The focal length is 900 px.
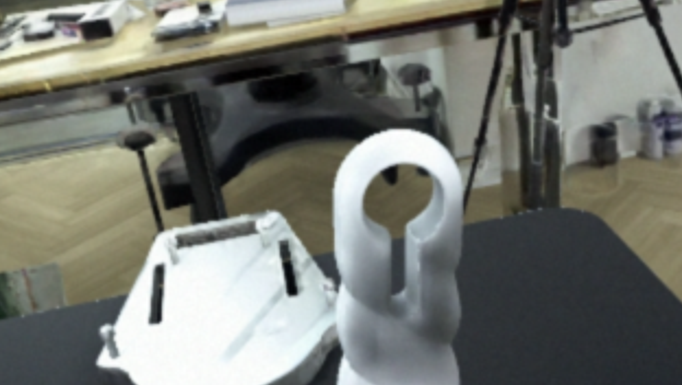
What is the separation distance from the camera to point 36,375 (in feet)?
2.329

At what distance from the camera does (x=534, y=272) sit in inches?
28.93

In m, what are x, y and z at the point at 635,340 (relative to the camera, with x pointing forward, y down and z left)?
(0.632, 0.107, -0.212)

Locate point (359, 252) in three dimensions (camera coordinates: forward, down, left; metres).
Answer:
(0.143, 0.010, -0.003)

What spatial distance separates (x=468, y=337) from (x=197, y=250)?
0.897 ft

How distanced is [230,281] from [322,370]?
13.7 centimetres

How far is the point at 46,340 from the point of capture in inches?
29.68

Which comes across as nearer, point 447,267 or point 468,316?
point 447,267

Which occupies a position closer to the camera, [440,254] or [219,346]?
[440,254]

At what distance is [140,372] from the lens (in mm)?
654

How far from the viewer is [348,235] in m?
0.142

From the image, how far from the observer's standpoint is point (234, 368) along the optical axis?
64.1 cm

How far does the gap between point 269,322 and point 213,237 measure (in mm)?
188

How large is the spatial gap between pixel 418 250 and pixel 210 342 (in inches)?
21.77

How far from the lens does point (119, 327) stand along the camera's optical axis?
71.6cm

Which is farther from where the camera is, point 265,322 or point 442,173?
point 265,322

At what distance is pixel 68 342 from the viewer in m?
0.746
